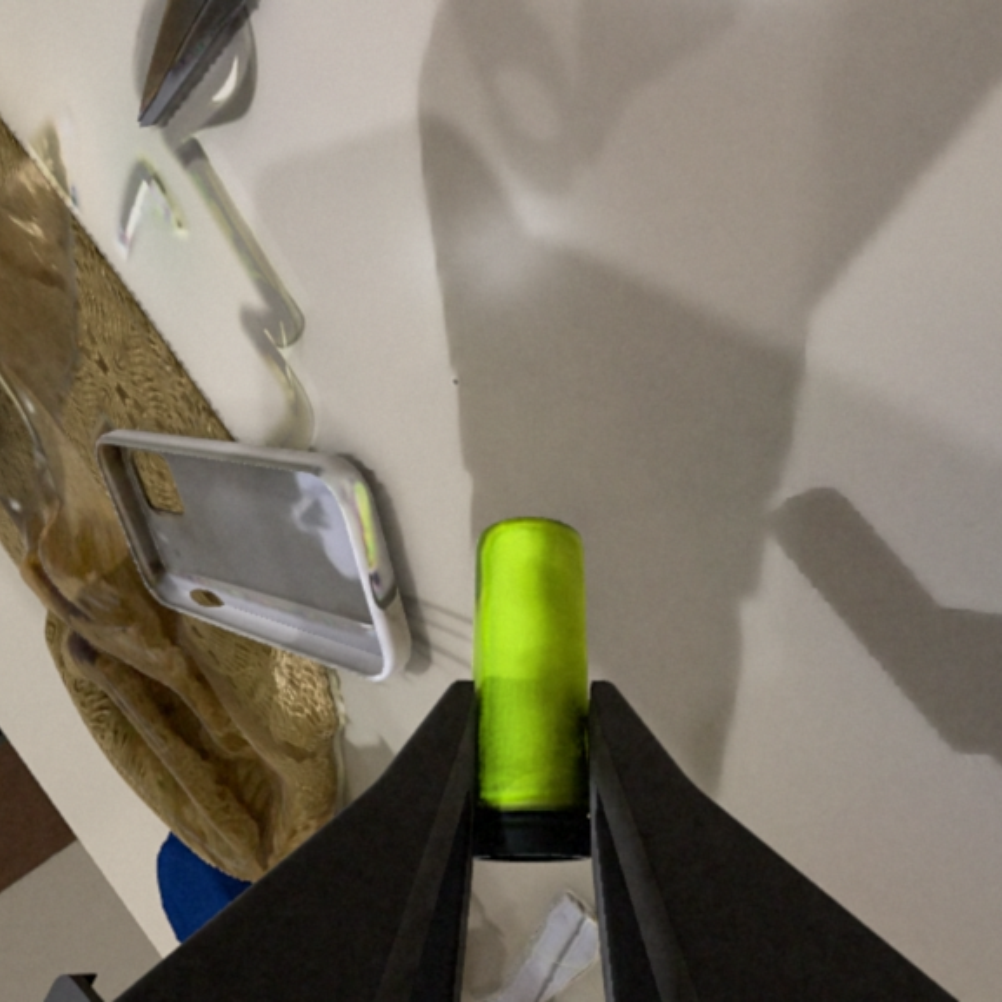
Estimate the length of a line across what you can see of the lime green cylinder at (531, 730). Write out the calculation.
Actual size: about 4.8 cm
Edges: (531, 517), (531, 862)
Apparent size = 862 - 517 = 345 px
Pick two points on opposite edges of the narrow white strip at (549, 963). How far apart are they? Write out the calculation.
Actual size: about 1.9 cm
Edges: (527, 947), (572, 980)
Apparent size = sqrt((572 - 527)^2 + (980 - 947)^2) = 56 px
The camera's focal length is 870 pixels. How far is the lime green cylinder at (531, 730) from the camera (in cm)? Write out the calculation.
Depth = focal length * actual size / apparent size = 870 * 4.8 / 345 = 12.1 cm
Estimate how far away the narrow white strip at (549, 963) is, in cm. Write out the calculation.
Depth = focal length * actual size / apparent size = 870 * 1.9 / 56 = 29.5 cm
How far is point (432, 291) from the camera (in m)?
0.201
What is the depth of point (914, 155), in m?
0.128
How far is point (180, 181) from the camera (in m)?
0.245
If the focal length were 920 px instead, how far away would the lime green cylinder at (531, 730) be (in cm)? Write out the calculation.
Depth = focal length * actual size / apparent size = 920 * 4.8 / 345 = 12.8 cm
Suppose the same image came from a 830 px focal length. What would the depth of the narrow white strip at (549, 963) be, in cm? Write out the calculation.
Depth = focal length * actual size / apparent size = 830 * 1.9 / 56 = 28.2 cm
